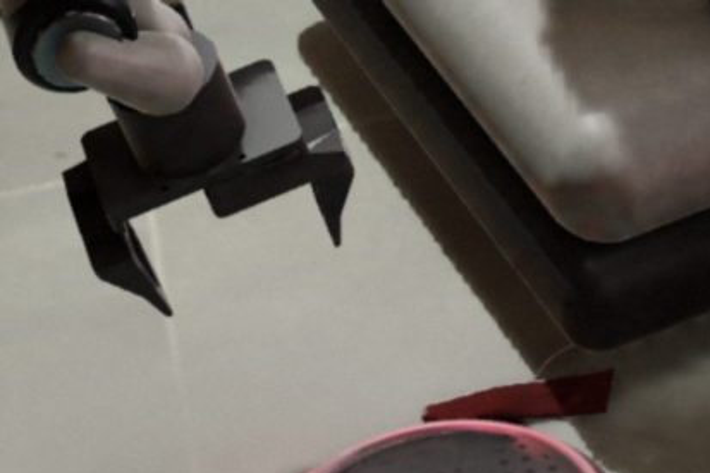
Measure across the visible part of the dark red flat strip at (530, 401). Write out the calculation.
Physical size ~ 11.5 cm
Edges: (421, 418), (609, 390)
Size in the image = sqrt((609 - 421)**2 + (418 - 390)**2) = 190 px
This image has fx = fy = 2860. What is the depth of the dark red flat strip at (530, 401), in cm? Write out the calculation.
Distance = focal length * physical size / size in the image = 2860 * 11.5 / 190 = 173.1 cm
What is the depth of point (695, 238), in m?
1.650
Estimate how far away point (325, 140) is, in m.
1.385
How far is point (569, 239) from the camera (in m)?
1.655
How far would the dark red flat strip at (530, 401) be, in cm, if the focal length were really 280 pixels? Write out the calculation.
Distance = focal length * physical size / size in the image = 280 * 11.5 / 190 = 16.9 cm
